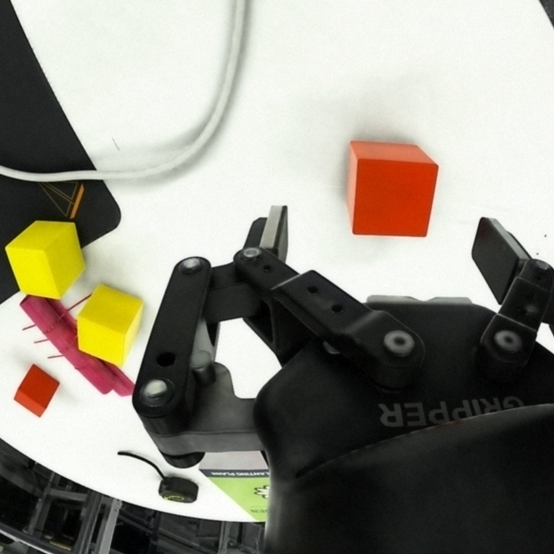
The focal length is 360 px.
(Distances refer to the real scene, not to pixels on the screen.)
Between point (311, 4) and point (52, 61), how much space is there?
199 millimetres

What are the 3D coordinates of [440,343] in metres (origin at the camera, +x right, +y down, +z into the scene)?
(0.039, 0.016, 0.078)

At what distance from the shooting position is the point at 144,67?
8.35 inches

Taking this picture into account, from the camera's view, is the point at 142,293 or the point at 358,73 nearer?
the point at 358,73

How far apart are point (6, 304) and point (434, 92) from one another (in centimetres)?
50.1

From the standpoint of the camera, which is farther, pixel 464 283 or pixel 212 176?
pixel 464 283

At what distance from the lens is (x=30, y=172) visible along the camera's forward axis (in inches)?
10.24

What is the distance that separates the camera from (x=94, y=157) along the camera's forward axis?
9.98 inches

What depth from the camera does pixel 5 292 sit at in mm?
349

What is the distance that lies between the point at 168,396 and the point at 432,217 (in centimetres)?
24.9

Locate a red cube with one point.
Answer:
[397,188]

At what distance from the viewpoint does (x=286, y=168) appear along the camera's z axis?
24.9cm

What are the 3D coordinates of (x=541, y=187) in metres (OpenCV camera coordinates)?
(0.214, -0.075, 0.230)

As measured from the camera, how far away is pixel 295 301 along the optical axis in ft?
0.28

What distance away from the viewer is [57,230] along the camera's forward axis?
272 mm

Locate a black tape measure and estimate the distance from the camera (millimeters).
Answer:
(181,493), 561 millimeters

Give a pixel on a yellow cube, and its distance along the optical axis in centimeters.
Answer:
[37, 248], 24.7 centimeters

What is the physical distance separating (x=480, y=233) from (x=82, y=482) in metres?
0.99

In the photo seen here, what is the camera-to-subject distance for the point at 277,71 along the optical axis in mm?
210

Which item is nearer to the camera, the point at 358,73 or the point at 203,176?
the point at 358,73
